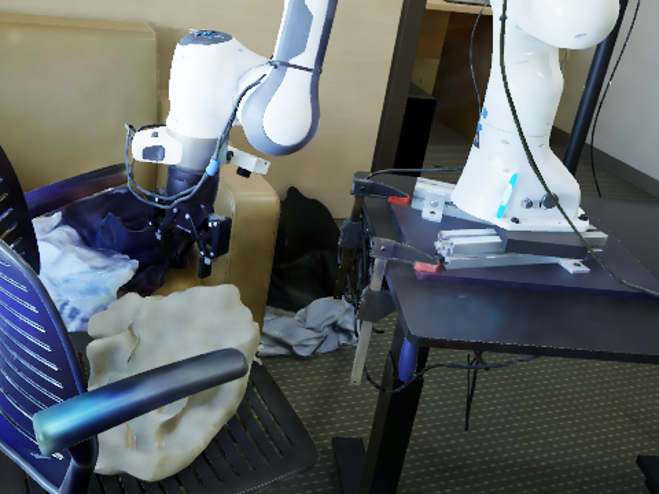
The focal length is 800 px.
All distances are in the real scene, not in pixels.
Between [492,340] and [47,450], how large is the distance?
573 millimetres

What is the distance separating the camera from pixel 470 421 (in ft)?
7.128

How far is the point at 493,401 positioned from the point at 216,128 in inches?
57.73

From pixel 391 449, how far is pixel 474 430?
2.334ft

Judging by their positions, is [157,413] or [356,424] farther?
[356,424]

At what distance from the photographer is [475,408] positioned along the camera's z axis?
223.5 centimetres

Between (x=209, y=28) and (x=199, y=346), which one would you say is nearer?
(x=199, y=346)

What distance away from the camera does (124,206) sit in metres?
1.623

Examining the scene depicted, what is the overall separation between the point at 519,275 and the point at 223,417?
50.6 centimetres

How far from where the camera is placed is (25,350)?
93.5 centimetres

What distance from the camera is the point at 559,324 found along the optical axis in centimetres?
114.8

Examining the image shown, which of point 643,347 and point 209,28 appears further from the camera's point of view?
point 209,28

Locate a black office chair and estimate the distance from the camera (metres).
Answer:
[3,445], 1.013 metres

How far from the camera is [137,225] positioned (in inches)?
63.07

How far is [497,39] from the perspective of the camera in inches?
48.10

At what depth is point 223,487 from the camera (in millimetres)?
1117

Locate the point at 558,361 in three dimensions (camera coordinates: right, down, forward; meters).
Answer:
(0.716, 0.359, 2.536)

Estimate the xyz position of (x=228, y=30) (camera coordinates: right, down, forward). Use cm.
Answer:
(-26.8, -57.4, 213.2)
